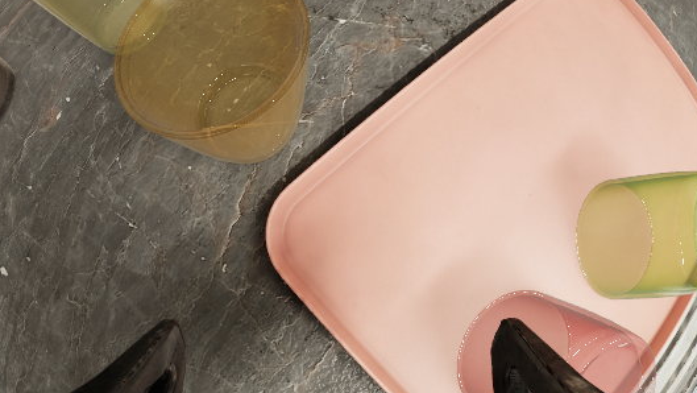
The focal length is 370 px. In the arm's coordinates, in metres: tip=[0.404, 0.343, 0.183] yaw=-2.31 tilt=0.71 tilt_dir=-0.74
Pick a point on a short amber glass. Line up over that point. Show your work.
Short amber glass: pixel (195, 92)
Where the gripper would land: (335, 299)
Gap right in the picture ~ -0.084 m
Gap up in the picture ~ 0.118 m
Picture right, in the arm's axes = (cos(yaw), sin(yaw)) = (cos(-2.31), sin(-2.31)) = (-0.674, -0.739)
Picture up, in the arm's axes = (-sin(yaw), cos(yaw)) = (0.739, -0.674)
Move = gap right * picture right + gap up * picture up = -0.084 * (-0.674, -0.739) + 0.118 * (0.739, -0.674) = (0.144, -0.017) m
Goal = tip + move = (0.404, 0.343) + (0.144, -0.017) = (0.548, 0.326) m
Length of the move = sqrt(0.144**2 + (-0.017)**2) = 0.145 m
Lined up to begin with (within 0.02 m)? 0.145 >= 0.02, so no
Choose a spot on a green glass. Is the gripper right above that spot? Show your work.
Green glass: pixel (633, 226)
Where the gripper would land: (335, 299)
Gap right in the picture ~ 0.164 m
Gap up in the picture ~ 0.037 m
Picture right, in the arm's axes = (cos(yaw), sin(yaw)) = (cos(-2.31), sin(-2.31)) = (-0.674, -0.739)
Picture up, in the arm's axes = (-sin(yaw), cos(yaw)) = (0.739, -0.674)
Move = gap right * picture right + gap up * picture up = 0.164 * (-0.674, -0.739) + 0.037 * (0.739, -0.674) = (-0.083, -0.146) m
Goal = tip + move = (0.404, 0.343) + (-0.083, -0.146) = (0.321, 0.197) m
Length of the move = sqrt((-0.083)**2 + (-0.146)**2) = 0.168 m
Lined up (within 0.02 m)? 0.168 >= 0.02, so no
